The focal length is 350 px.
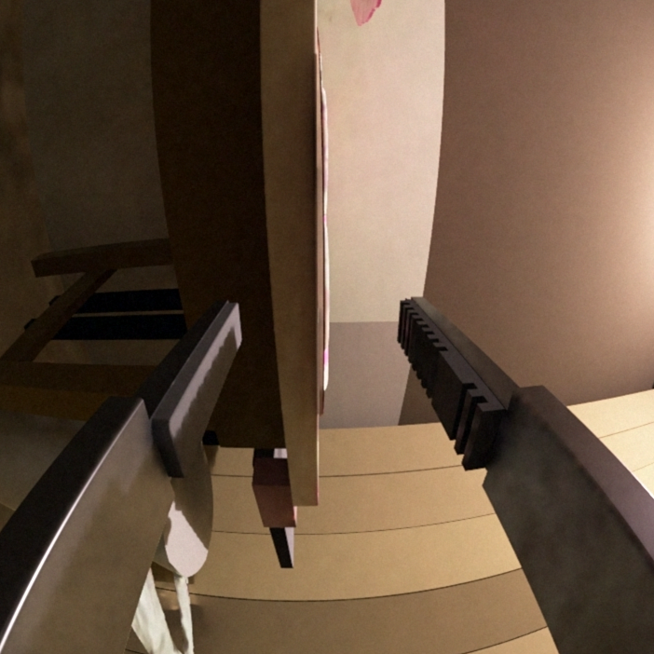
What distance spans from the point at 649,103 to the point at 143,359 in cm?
197.8

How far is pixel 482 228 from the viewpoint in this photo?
918 millimetres

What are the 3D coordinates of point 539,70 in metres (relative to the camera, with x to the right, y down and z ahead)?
(0.582, -0.693, 0.657)

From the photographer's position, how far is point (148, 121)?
27.95 inches

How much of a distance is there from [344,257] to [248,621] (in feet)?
3.389

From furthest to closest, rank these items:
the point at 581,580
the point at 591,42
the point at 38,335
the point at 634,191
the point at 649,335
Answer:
the point at 649,335, the point at 634,191, the point at 591,42, the point at 38,335, the point at 581,580

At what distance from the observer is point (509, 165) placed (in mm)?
815

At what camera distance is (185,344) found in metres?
0.068

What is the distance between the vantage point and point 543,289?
103.4cm

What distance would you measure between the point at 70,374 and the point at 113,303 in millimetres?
582

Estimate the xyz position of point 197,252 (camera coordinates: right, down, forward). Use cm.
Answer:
(-9.6, -5.5, 24.8)

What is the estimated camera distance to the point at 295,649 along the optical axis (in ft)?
2.061

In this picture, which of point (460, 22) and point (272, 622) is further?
point (272, 622)

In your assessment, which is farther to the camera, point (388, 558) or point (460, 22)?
point (388, 558)

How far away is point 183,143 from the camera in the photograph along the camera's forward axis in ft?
0.668

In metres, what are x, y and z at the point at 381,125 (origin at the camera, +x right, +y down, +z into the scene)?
(0.136, -0.493, 0.762)

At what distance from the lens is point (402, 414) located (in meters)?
1.307

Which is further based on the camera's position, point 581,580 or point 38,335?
point 38,335

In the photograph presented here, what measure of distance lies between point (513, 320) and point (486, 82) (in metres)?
0.759

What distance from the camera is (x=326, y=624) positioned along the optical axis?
0.693 meters

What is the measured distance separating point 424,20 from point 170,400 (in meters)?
0.973

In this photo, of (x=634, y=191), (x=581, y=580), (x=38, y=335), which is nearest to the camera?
(x=581, y=580)

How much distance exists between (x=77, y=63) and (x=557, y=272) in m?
1.574
